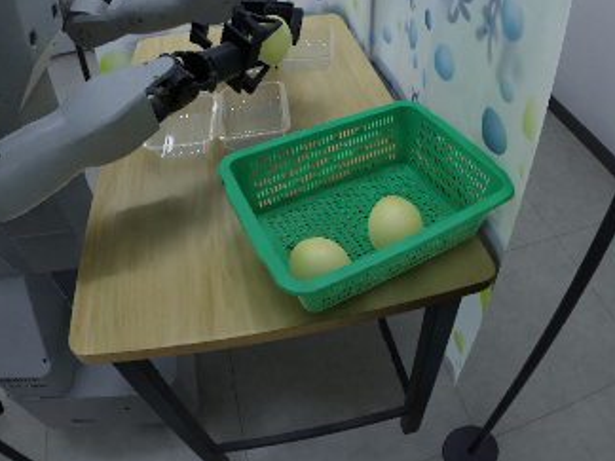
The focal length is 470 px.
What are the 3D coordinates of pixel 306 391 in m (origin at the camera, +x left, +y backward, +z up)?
(0.012, -1.293, -0.458)

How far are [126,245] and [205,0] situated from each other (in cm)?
52.6

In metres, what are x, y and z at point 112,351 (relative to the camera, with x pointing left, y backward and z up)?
(0.255, -0.576, -0.165)

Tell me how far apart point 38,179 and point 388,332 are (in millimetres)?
920

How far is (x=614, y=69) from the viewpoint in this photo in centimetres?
160.8

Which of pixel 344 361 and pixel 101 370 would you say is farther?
pixel 344 361

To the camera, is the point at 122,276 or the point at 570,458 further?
the point at 570,458

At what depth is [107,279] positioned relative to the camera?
65.7 cm

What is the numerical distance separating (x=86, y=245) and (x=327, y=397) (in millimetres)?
822

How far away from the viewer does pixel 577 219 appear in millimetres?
1633

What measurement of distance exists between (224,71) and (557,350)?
48.62 inches

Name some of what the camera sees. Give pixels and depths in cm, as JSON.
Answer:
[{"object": "green plastic basket", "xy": [359, 272], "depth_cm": 51.4}]

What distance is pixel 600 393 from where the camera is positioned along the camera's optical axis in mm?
1158

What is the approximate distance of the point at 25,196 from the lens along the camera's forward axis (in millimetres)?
564

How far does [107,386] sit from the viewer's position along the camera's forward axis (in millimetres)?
1056

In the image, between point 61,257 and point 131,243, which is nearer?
point 131,243

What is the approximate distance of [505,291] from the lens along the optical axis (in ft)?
4.779

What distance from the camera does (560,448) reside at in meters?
1.075
